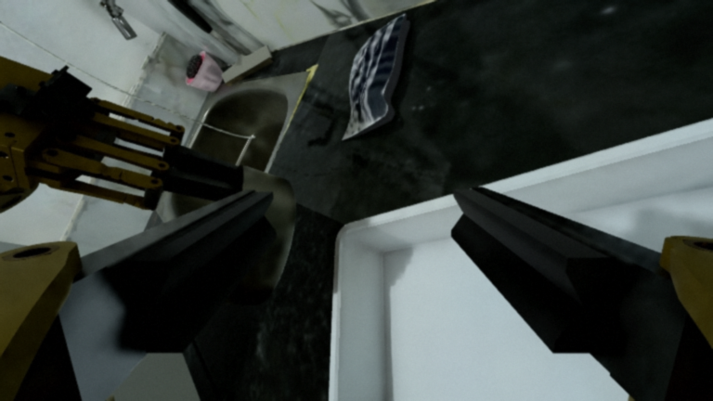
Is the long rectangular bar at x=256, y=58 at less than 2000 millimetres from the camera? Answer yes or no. yes
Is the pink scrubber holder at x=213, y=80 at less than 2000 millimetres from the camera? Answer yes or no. yes
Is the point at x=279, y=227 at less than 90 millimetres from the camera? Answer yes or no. no
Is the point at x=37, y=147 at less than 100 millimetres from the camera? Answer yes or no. no
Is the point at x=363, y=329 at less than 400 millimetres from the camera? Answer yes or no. yes
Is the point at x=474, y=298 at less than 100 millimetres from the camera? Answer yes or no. no
